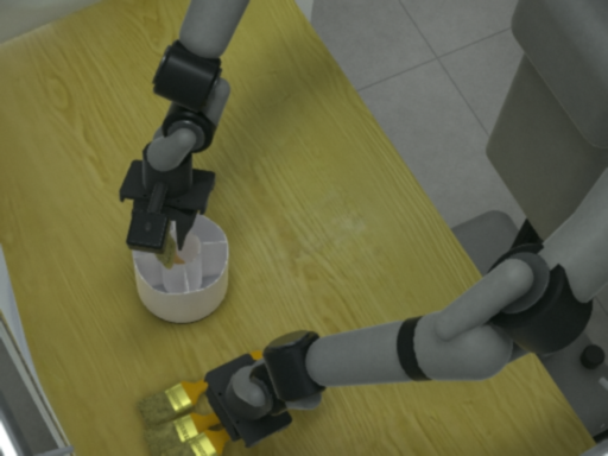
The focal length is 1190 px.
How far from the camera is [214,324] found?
160.5 cm

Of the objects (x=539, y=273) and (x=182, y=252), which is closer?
(x=539, y=273)

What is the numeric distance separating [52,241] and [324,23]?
4.148 ft

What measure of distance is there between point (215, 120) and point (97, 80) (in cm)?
50.6

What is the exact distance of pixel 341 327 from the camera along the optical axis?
1.616 meters

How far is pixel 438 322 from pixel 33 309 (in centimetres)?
68.7

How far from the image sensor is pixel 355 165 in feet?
5.671

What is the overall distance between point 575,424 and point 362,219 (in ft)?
1.324

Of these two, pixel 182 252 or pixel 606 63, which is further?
pixel 182 252

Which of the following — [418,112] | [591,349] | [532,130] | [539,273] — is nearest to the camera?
[539,273]

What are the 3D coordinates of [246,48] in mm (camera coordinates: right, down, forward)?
(-87, -272, 1806)

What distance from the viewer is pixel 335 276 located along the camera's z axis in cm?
164.9

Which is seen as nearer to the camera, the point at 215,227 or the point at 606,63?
the point at 606,63

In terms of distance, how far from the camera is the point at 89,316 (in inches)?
62.93

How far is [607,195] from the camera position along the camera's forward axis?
1081mm

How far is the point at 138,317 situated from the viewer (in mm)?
1602

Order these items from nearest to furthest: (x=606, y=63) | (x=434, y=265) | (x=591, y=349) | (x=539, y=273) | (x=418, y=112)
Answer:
(x=539, y=273)
(x=606, y=63)
(x=434, y=265)
(x=591, y=349)
(x=418, y=112)

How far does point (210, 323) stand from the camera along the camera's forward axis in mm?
1606

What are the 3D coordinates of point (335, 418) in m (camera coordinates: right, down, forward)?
(0.041, 0.249, 1.559)

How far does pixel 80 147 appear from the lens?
171.1 cm

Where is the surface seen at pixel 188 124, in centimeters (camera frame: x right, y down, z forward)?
(-12.6, -11.3, 129.8)

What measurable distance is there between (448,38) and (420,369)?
5.611ft

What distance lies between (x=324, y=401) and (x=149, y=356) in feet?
0.787
